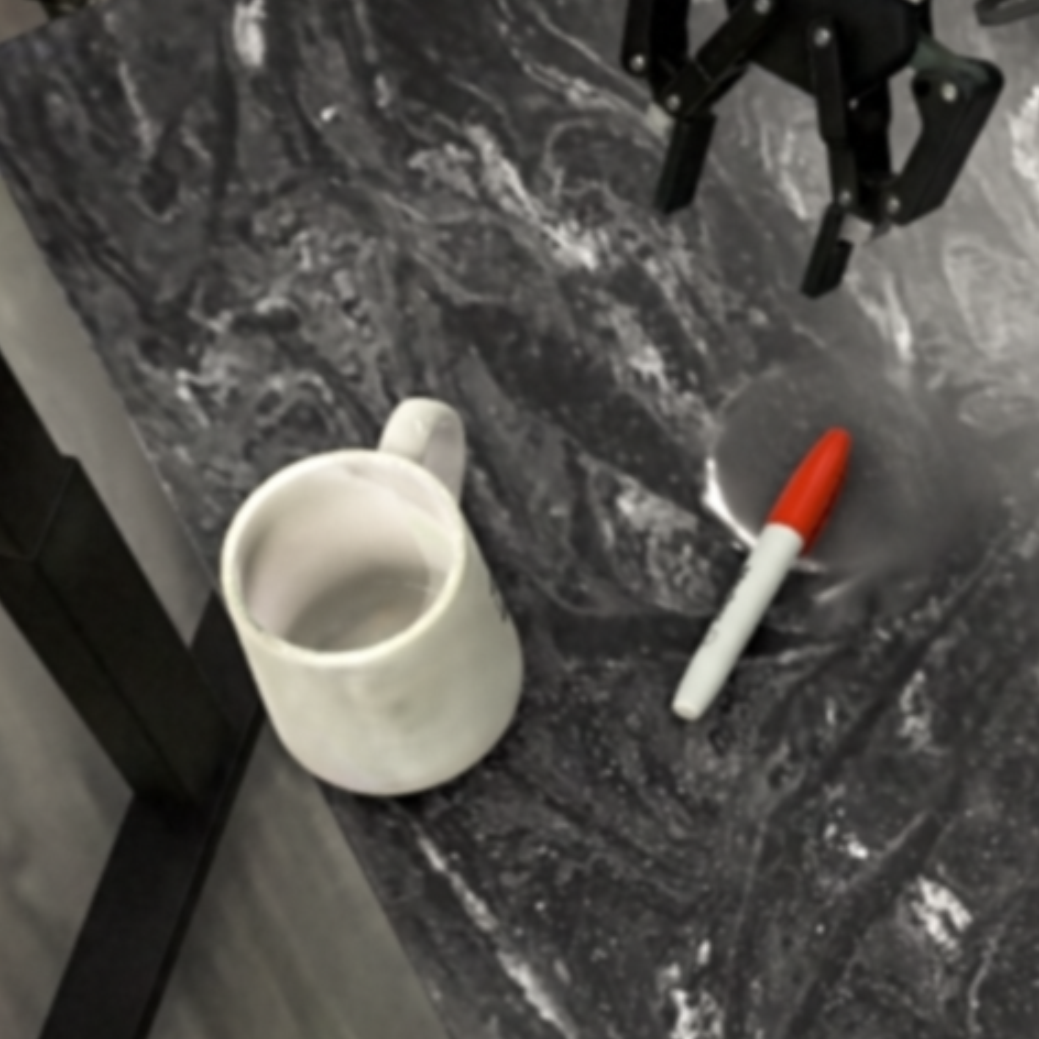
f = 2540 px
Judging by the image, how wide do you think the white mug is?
9.3 cm
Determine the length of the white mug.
13.2 cm
